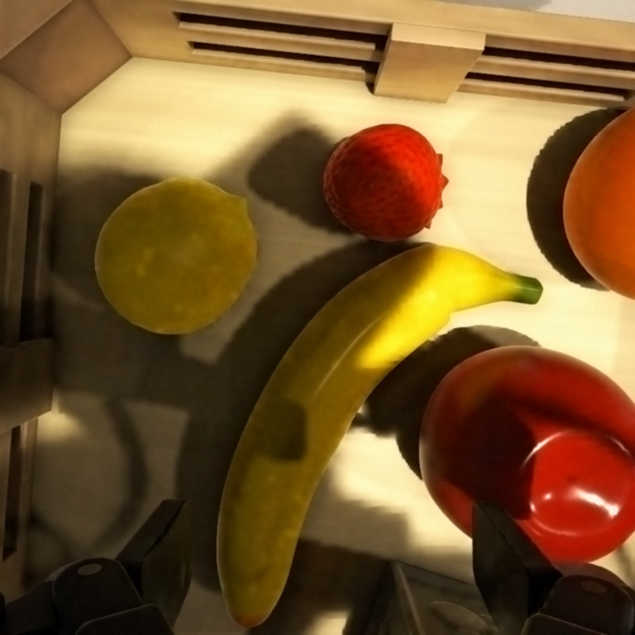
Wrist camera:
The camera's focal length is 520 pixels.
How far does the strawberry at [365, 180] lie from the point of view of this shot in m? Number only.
0.175
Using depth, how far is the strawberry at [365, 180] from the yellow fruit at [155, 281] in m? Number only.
0.077
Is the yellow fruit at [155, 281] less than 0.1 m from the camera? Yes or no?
No.
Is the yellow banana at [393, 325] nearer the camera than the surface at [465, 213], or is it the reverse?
yellow banana at [393, 325]
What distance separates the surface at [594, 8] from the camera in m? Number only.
0.223
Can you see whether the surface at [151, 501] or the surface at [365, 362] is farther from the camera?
surface at [151, 501]
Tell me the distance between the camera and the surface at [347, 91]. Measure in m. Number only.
0.218
